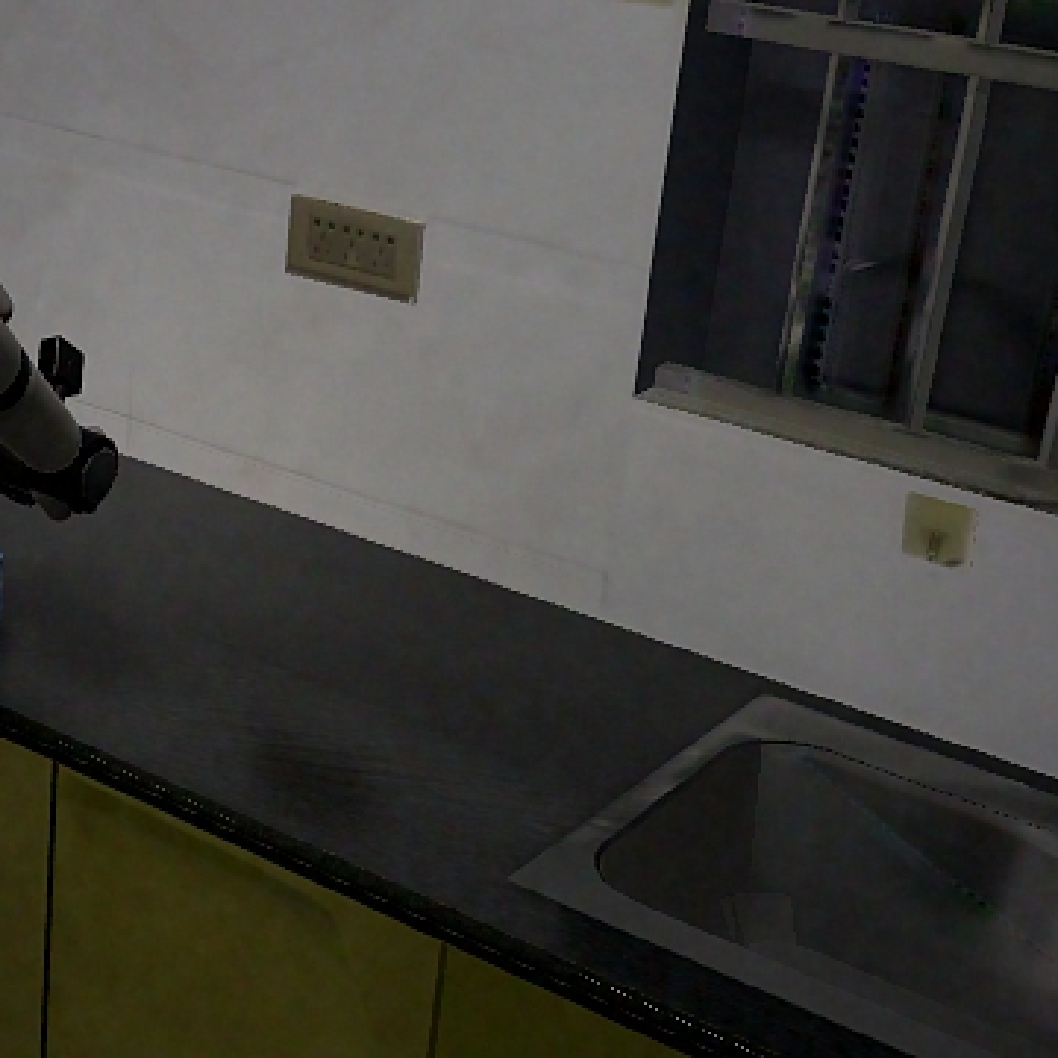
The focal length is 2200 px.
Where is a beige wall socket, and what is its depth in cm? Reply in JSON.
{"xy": [383, 254], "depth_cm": 214.9}
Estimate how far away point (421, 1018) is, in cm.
169.7
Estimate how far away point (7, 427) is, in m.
1.671
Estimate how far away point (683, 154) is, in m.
1.965
